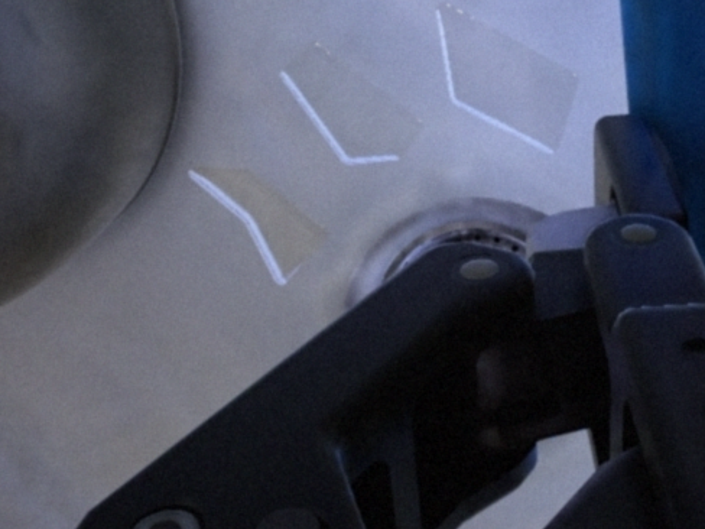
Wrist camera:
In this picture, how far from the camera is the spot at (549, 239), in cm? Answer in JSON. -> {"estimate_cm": 13.5}
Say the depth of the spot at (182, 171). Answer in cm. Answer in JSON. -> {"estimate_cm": 44.8}
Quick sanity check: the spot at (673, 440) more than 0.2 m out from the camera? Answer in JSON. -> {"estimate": false}
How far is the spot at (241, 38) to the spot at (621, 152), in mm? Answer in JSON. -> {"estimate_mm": 289}
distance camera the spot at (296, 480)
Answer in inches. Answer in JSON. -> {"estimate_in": 3.6}
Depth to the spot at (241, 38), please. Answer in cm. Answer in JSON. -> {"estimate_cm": 41.8}
